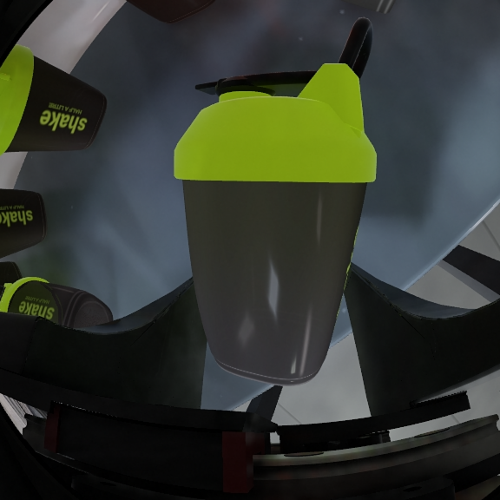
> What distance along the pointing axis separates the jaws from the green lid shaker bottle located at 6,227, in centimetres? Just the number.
5.4
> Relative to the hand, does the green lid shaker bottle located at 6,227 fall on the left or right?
left
